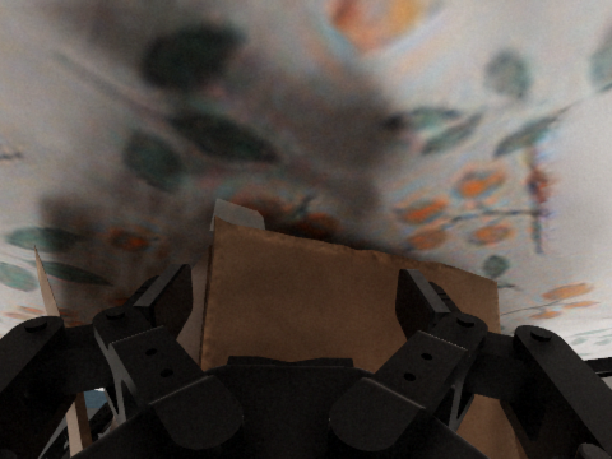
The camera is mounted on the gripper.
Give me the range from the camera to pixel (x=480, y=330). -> 101mm
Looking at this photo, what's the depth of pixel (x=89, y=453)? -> 63mm
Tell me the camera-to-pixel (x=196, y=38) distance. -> 99mm
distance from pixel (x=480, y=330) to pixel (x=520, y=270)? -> 143mm
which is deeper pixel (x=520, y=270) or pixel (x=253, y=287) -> Pixel (x=520, y=270)
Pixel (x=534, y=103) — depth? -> 116mm
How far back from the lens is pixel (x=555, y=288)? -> 241mm
